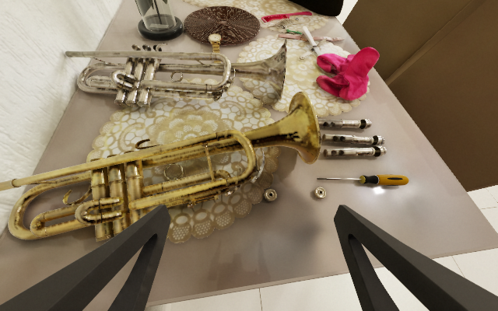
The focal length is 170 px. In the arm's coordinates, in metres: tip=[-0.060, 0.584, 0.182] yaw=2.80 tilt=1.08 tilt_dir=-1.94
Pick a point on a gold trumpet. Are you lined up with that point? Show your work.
Gold trumpet: at (118, 202)
Where the gripper would land, going straight down: (242, 235)
Error right in the image ≈ -0.172 m
Error up in the image ≈ 0.037 m
Image right, in the arm's axes = (cos(yaw), sin(yaw)) = (cos(2.80), sin(2.80)) = (-0.942, 0.335)
Image up, in the arm's axes = (-sin(yaw), cos(yaw)) = (-0.335, -0.942)
Move = error right × image right + error up × image up = -0.172 × (-0.942, 0.335) + 0.037 × (-0.335, -0.942) = (0.150, -0.092) m
New position = tip + move = (-0.060, 0.584) + (0.150, -0.092) = (0.090, 0.492) m
Length of the move = √(0.150² + (-0.092)²) = 0.176 m
Lined up (within 0.02 m)? 0.176 ≥ 0.02, so no
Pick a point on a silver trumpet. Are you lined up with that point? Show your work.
Silver trumpet: at (131, 92)
Where the gripper would land, going straight down: (242, 235)
Error right in the image ≈ -0.238 m
Error up in the image ≈ 0.267 m
Image right, in the arm's axes = (cos(yaw), sin(yaw)) = (cos(2.80), sin(2.80)) = (-0.942, 0.335)
Image up, in the arm's axes = (-sin(yaw), cos(yaw)) = (-0.335, -0.942)
Move = error right × image right + error up × image up = -0.238 × (-0.942, 0.335) + 0.267 × (-0.335, -0.942) = (0.135, -0.331) m
New position = tip + move = (-0.060, 0.584) + (0.135, -0.331) = (0.075, 0.253) m
Length of the move = √(0.135² + (-0.331)²) = 0.357 m
Lined up (within 0.02 m)? 0.357 ≥ 0.02, so no
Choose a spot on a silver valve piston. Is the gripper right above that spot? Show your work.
Silver valve piston: at (353, 139)
Where the gripper would land, going straight down: (242, 235)
Error right in the image ≈ 0.223 m
Error up in the image ≈ 0.180 m
Image right, in the arm's axes = (cos(yaw), sin(yaw)) = (cos(2.80), sin(2.80)) = (-0.942, 0.335)
Image up, in the arm's axes = (-sin(yaw), cos(yaw)) = (-0.335, -0.942)
Move = error right × image right + error up × image up = 0.223 × (-0.942, 0.335) + 0.180 × (-0.335, -0.942) = (-0.270, -0.095) m
New position = tip + move = (-0.060, 0.584) + (-0.270, -0.095) = (-0.330, 0.489) m
Length of the move = √((-0.270)² + (-0.095)²) = 0.286 m
Lined up (within 0.02 m)? 0.286 ≥ 0.02, so no
